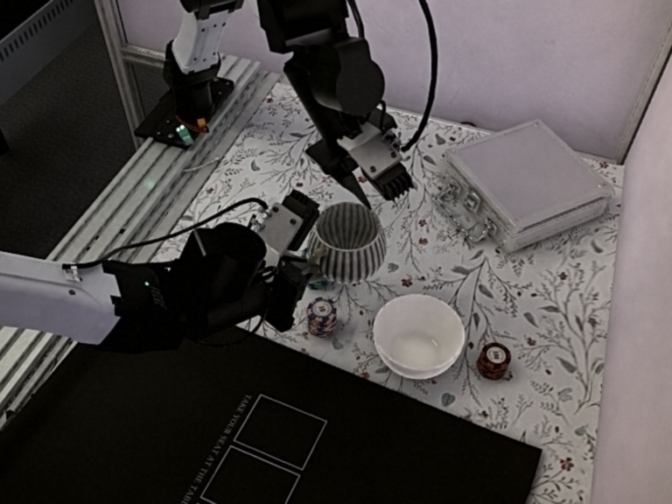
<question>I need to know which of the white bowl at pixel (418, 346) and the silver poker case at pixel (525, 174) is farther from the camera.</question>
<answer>silver poker case</answer>
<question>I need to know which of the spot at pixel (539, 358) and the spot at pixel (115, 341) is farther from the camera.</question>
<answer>spot at pixel (539, 358)</answer>
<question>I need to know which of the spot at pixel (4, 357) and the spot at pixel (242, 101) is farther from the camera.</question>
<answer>spot at pixel (242, 101)</answer>
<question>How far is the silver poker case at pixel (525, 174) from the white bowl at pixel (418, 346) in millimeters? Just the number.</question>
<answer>355</answer>
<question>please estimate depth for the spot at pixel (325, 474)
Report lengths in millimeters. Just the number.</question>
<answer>824</answer>
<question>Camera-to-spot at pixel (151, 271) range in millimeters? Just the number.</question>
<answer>694</answer>
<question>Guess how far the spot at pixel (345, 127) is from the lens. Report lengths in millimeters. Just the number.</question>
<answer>724</answer>
